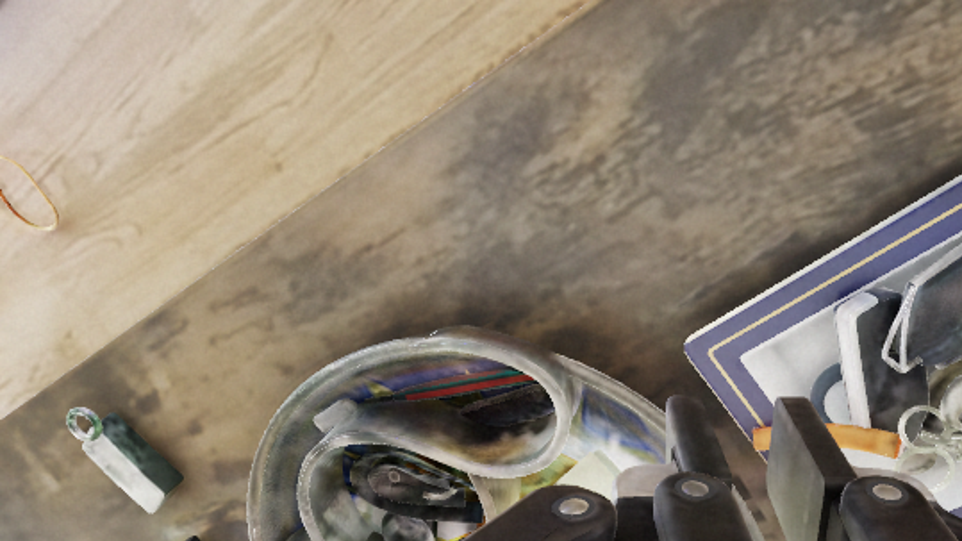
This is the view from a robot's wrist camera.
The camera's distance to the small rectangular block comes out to 46.0 cm.
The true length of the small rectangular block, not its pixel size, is 7.0 cm.
